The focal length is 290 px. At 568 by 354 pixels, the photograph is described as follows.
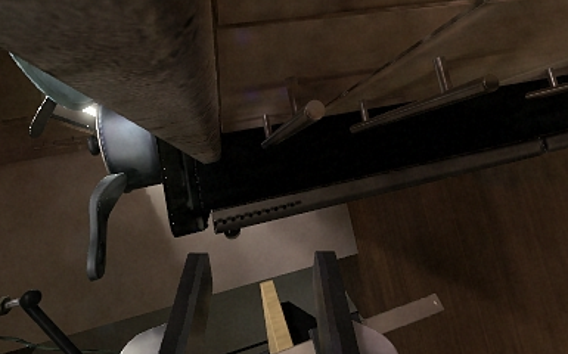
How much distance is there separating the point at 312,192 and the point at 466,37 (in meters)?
0.291

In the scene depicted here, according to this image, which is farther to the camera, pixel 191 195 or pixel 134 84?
pixel 191 195

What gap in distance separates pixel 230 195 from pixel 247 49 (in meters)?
0.300

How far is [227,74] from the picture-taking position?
162mm

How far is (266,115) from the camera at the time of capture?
1.054 feet

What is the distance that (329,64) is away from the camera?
0.182 meters

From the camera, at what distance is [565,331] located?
906 millimetres

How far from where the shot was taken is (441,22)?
0.489 ft

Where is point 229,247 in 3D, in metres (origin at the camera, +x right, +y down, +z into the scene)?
(-0.378, 0.429, 1.984)

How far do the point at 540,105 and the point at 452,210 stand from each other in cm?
70.7

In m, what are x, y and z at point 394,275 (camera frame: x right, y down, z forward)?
(0.608, 0.512, 1.750)

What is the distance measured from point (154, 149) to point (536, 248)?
1.061m

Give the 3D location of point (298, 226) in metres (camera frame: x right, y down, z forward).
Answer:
(0.088, 0.305, 2.081)

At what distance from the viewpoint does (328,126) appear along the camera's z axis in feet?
1.456

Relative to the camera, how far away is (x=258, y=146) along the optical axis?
16.55 inches

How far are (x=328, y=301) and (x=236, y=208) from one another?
330mm

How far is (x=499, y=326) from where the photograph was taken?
113.0cm

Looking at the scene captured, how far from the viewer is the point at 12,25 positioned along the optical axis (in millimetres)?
26

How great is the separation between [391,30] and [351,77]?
0.280 feet
